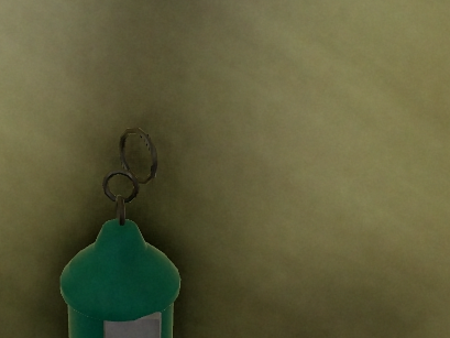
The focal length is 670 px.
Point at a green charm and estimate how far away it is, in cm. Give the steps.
Position in the image: (103, 297)
Opposite edges: (60, 281), (180, 281)
Size in pixels = 180 − 60 = 120 px
Real size ≈ 1.7 cm
Depth = focal length × real size ÷ size in pixels = 670 × 1.7 ÷ 120 = 9.5 cm
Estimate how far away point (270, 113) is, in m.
0.10
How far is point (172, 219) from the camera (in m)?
0.11
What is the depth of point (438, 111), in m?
0.10
